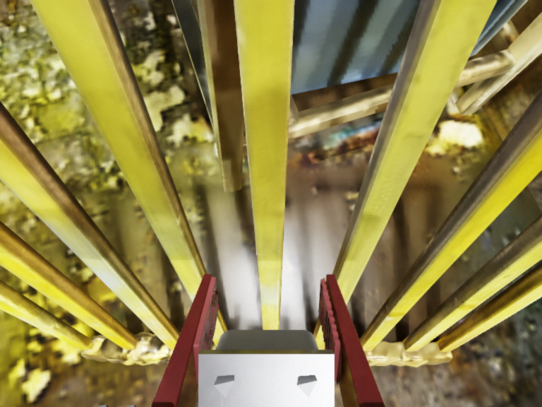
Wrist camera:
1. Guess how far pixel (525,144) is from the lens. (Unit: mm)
142 mm, roughly.
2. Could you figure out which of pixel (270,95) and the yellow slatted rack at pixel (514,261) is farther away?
The yellow slatted rack at pixel (514,261), it's more distant.
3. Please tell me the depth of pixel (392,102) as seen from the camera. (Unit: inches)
Approximately 5.1 in.
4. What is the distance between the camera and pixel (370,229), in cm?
Close to 18.9 cm.
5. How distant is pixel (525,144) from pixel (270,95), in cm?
About 11.0 cm.
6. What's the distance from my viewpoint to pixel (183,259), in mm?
Estimated at 220 mm.
